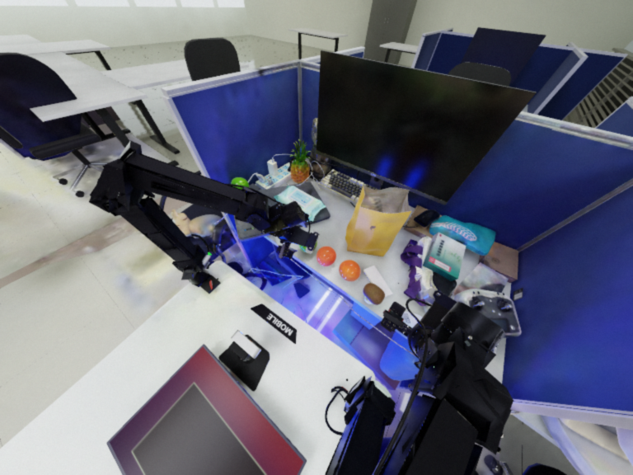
**Question:** Estimate the yellow paper bag at (x=373, y=217)'s real width, not how big it looks in the image.
**Answer:** approximately 6.3 inches

**Question:** The black monitor at (x=414, y=125) and the brown cardboard box at (x=509, y=256): which of them is farther from the lens?
**Answer:** the brown cardboard box

**Question:** How far would I have to move to get from the brown cardboard box at (x=509, y=256) to the yellow paper bag at (x=373, y=217) in a straight line?
**Answer:** approximately 26.1 inches

